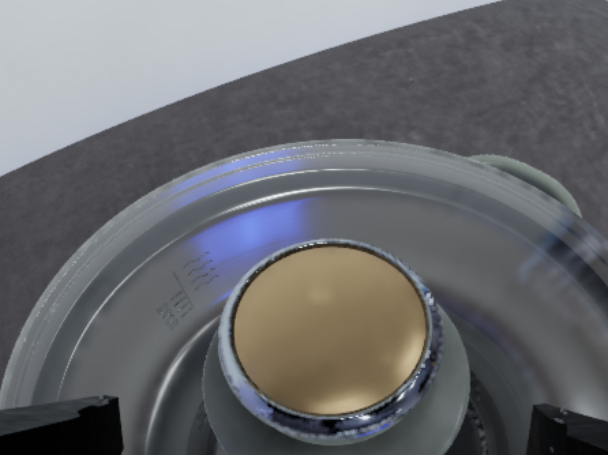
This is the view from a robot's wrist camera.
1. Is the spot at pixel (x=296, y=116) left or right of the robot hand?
left
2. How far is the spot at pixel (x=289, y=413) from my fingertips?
about 0.6 inches
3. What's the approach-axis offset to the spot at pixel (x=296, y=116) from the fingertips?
about 15.2 inches
